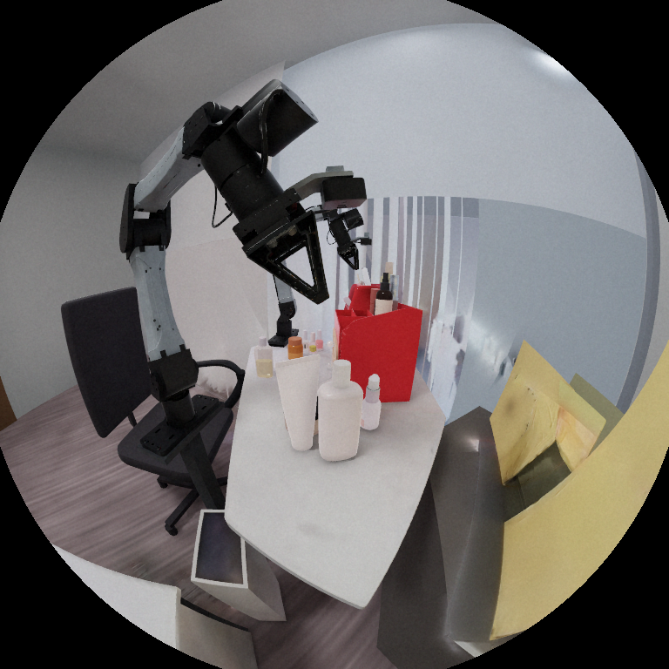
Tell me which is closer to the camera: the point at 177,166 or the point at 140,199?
the point at 177,166

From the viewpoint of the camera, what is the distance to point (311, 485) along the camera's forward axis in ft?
1.02

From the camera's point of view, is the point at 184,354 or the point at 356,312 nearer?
the point at 184,354

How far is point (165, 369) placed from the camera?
32.0 centimetres

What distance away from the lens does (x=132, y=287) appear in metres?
0.78

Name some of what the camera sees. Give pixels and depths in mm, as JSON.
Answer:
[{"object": "tall whitish box", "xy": [229, 574], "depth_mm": 242}, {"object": "white squeeze tube", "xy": [301, 399], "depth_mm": 359}, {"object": "white bottle", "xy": [332, 433], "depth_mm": 340}, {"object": "yellow-orange paper", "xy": [571, 439], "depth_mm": 257}]

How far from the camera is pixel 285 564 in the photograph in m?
0.18

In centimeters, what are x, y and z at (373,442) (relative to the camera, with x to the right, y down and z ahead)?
(7.1, 19.7, 41.2)

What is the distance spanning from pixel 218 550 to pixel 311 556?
25.3 cm

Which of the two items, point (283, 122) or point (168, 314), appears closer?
point (283, 122)

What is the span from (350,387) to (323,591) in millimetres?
276

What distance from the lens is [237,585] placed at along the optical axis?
0.730ft

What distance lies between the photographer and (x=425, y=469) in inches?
13.28

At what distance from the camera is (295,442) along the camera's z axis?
379mm

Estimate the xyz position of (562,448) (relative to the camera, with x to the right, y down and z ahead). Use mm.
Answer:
(420, 210, 271)

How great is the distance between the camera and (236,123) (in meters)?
0.16

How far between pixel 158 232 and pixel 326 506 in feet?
1.70

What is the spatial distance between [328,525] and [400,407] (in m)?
0.33
